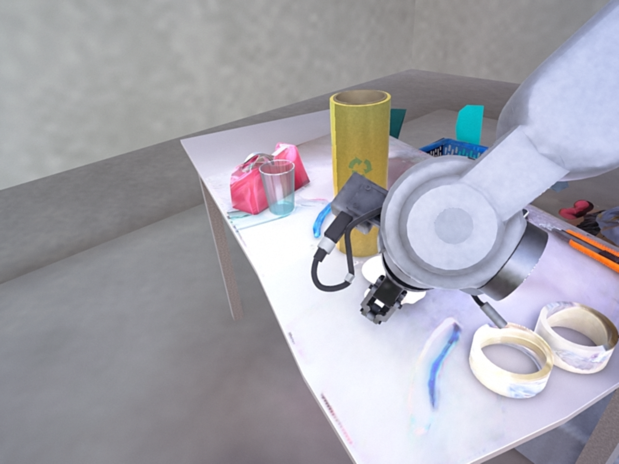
**How far does the camera sit from the clear drinking glass at <273, 177>, in meters?**
Along the camera's viewing axis, the clear drinking glass at <273, 177> is 0.794 m out.

**Need the closer of the tape roll at <486, 337> and point <360, 155> to the camera.**
Of the tape roll at <486, 337> and point <360, 155>, the one in front from the camera's view is the tape roll at <486, 337>.

**Compute the depth of the orange utility knife at <595, 249> in camera coordinates. Answer in meters.**
The depth of the orange utility knife at <595, 249> is 0.675 m.

**Tell me how far into the scene point <517, 241> sits, measured from the camera. Answer in meters.**
Point <517, 241> is at a depth of 0.252 m.

